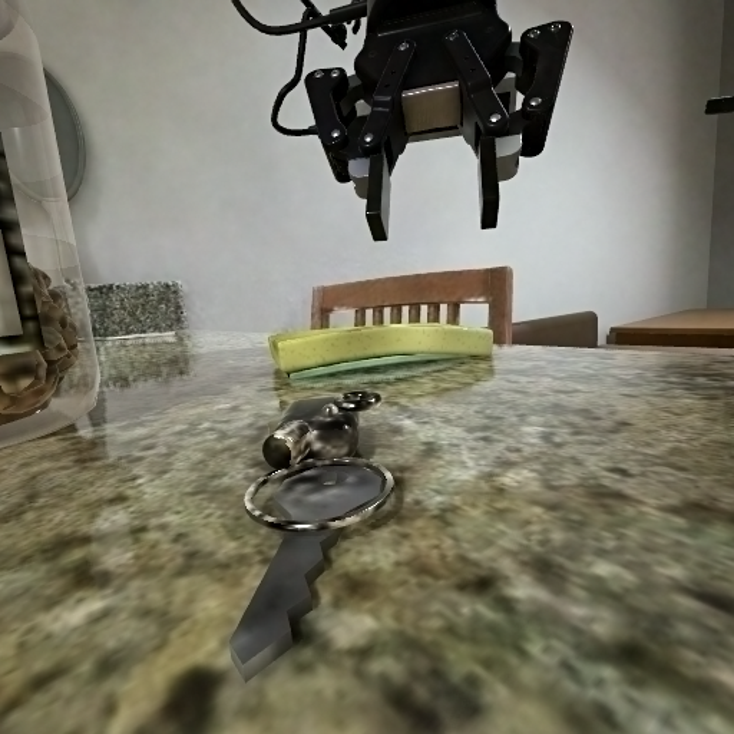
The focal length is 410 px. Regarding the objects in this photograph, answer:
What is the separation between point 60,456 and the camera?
109 millimetres

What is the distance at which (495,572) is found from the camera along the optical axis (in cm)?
5.2

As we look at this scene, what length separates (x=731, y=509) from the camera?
6.1cm

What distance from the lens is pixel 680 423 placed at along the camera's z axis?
0.323ft

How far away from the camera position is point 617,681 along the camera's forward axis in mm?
37

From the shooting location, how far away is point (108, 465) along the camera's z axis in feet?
0.329

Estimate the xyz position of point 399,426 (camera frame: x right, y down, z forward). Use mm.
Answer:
(9, 16, 113)

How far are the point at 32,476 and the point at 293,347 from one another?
0.108 m

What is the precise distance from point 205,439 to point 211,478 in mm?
29

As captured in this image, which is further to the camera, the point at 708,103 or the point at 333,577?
the point at 708,103

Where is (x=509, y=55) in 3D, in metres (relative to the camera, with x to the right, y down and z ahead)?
(0.074, -0.163, 0.215)

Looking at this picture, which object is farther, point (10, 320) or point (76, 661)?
point (10, 320)

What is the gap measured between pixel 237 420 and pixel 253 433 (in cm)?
1.7

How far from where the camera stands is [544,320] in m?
1.653

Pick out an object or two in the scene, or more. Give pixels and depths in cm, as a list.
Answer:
- wooden chair (496, 284): 73.4 cm
- yellow green sponge (357, 351): 19.8 cm

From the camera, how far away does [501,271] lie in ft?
2.402

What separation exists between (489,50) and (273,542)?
24.7 centimetres

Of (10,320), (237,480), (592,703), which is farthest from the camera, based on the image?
(10,320)
